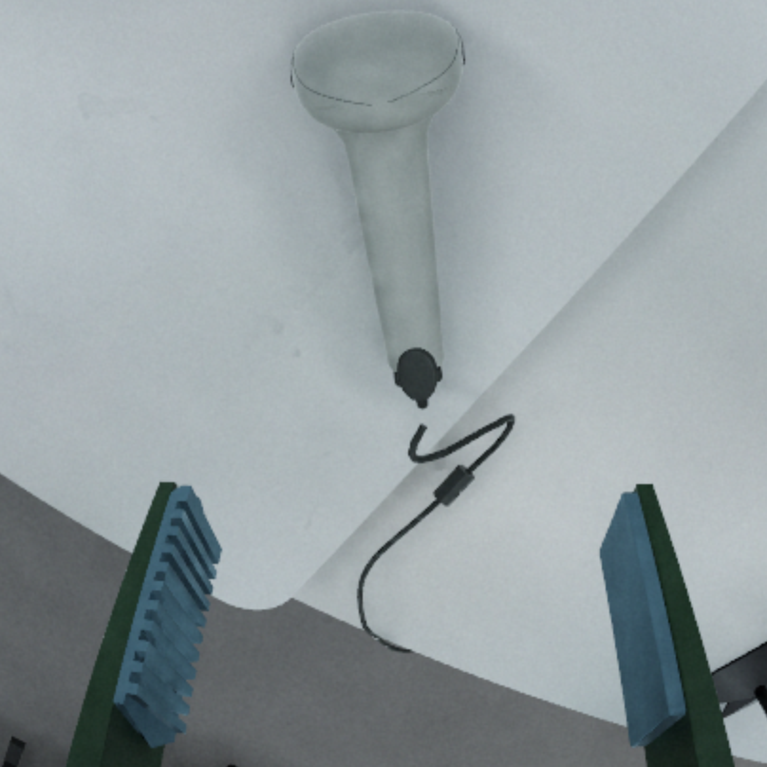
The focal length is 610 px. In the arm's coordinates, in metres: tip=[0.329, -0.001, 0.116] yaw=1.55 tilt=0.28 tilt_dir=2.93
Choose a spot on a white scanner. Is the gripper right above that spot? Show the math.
White scanner: at (411, 54)
Spot straight below the gripper: (398, 281)
Gap right in the picture ≈ 0.006 m
Gap up in the picture ≈ 0.097 m
Picture right, in the arm's axes = (cos(yaw), sin(yaw)) = (cos(1.55), sin(1.55)) = (0.021, 1.000)
Picture up, in the arm's axes = (-sin(yaw), cos(yaw)) = (-1.000, 0.021)
Move = gap right · picture right + gap up · picture up = 0.006 · (0.021, 1.000) + 0.097 · (-1.000, 0.021) = (-0.097, 0.008) m
New position = tip + move = (0.329, -0.001) + (-0.097, 0.008) = (0.232, 0.007) m
Distance to move = √((-0.097)² + 0.008²) = 0.097 m
Lined up (within 0.02 m)? 0.097 ≥ 0.02, so no
